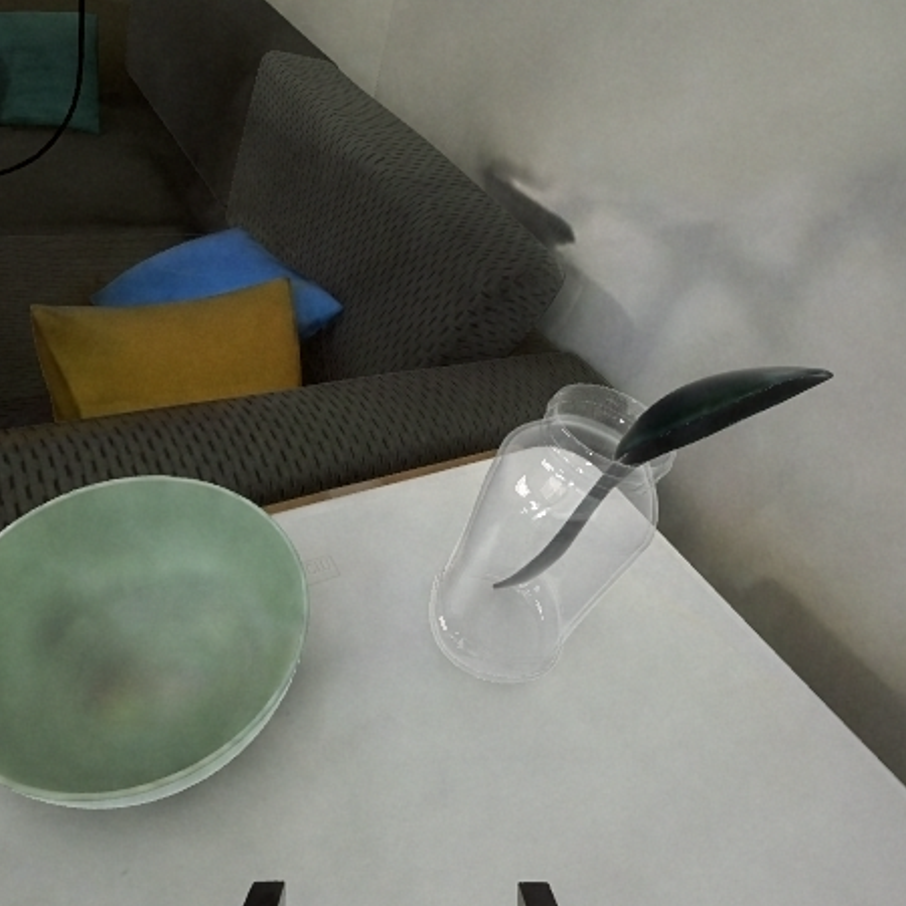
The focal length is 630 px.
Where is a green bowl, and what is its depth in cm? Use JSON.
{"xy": [137, 623], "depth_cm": 33.6}
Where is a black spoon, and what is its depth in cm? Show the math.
Location: (719, 397)
Edge pixels: (616, 448), (793, 366)
Apparent span = √((793 − 616)² + (448 − 366)²) = 195 px
Actual span ≈ 6.7 cm
Depth = focal length × actual span ÷ apparent span = 630 × 6.7 ÷ 195 = 21.6 cm
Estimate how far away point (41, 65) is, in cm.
126.2
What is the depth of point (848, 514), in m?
0.582
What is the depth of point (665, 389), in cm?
71.8
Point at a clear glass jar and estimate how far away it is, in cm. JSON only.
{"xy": [516, 538], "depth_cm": 29.2}
